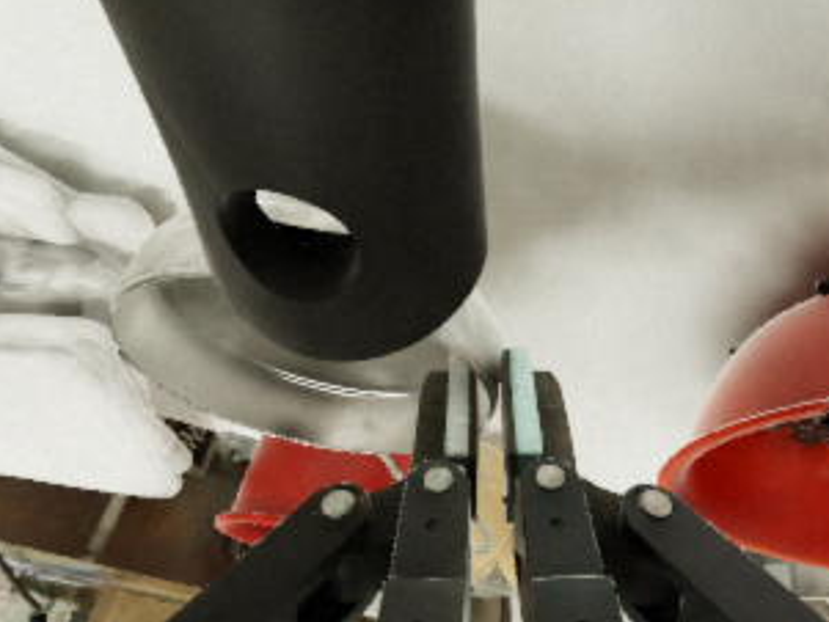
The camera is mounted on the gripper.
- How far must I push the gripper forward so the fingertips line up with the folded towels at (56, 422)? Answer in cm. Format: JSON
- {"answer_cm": 5.1}
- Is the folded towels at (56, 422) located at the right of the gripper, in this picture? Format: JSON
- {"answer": false}
